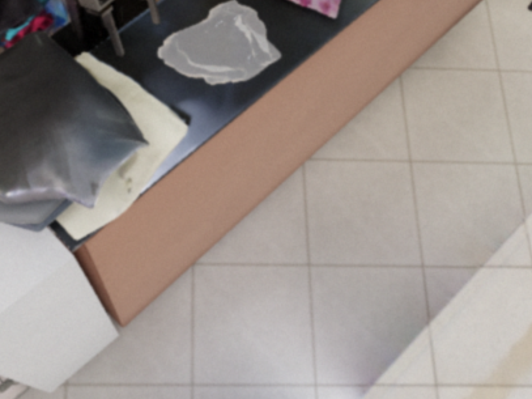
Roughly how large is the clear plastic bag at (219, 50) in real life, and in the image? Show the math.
True size ≈ 19.9 cm
Edge pixels: (183, 74), (262, 23)
Size in pixels = √((262 - 183)² + (74 - 23)²) = 94 px
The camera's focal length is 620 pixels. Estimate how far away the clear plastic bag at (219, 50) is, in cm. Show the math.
Depth = focal length × true size / size in pixels = 620 × 19.9 / 94 = 131.3 cm
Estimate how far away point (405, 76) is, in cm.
258.0
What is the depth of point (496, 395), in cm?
217.3
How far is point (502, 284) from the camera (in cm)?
230.6
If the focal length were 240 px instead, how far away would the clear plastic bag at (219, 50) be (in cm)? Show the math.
Depth = focal length × true size / size in pixels = 240 × 19.9 / 94 = 50.8 cm
